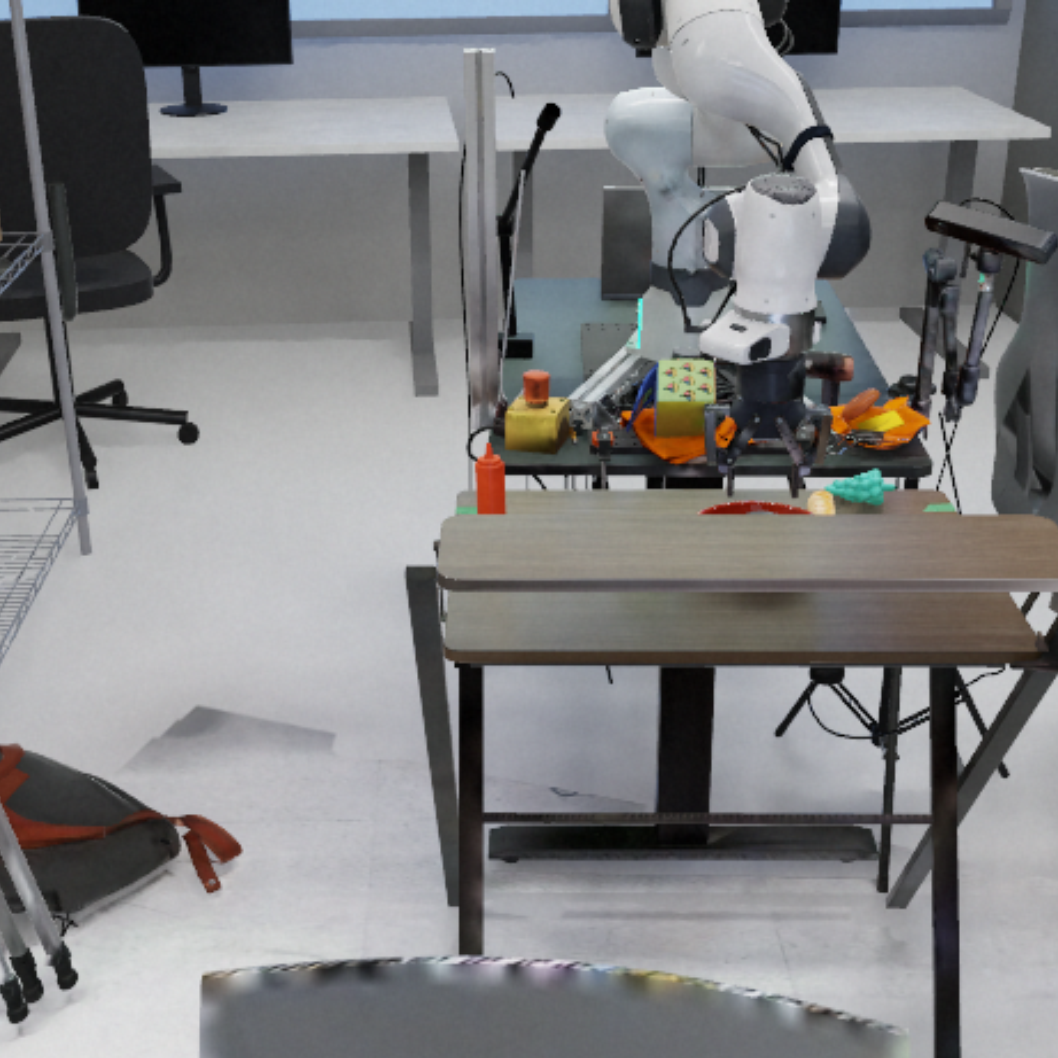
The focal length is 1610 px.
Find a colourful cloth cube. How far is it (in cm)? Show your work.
Pixel: (685, 393)
Endpoints: (671, 360), (671, 438)
Apparent size = 438 − 360 = 78 px
Physical size ≈ 10.5 cm
Depth = focal length × physical size ÷ apparent size = 1610 × 10.5 ÷ 78 = 216.7 cm
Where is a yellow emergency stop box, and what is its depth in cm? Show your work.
Pixel: (547, 416)
Endpoints: (531, 371), (531, 452)
Apparent size = 452 − 371 = 81 px
Physical size ≈ 10.9 cm
Depth = focal length × physical size ÷ apparent size = 1610 × 10.9 ÷ 81 = 216.7 cm
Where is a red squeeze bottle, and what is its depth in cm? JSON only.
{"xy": [487, 499], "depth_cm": 193.7}
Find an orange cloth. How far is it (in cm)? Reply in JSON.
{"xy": [912, 423], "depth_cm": 219.4}
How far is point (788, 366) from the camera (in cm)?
172.1
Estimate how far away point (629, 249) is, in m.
2.850
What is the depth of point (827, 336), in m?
2.697
